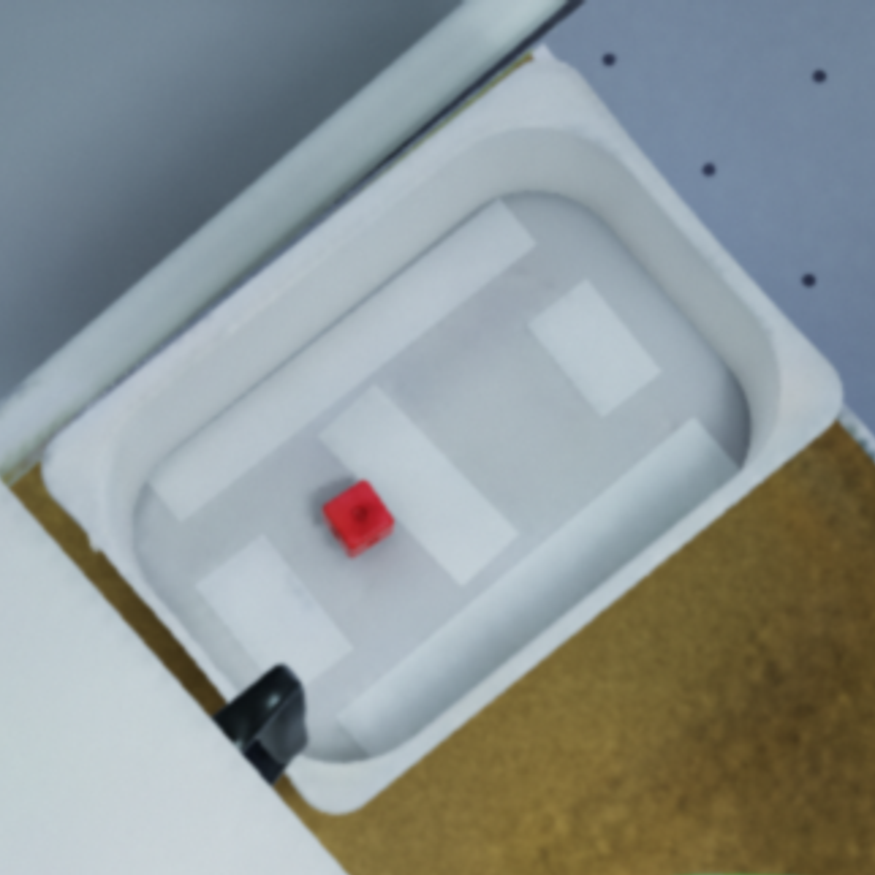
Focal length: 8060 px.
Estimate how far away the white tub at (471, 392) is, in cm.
497.1
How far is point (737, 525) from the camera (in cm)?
498.7
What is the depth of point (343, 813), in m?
4.96
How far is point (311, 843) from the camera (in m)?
4.32
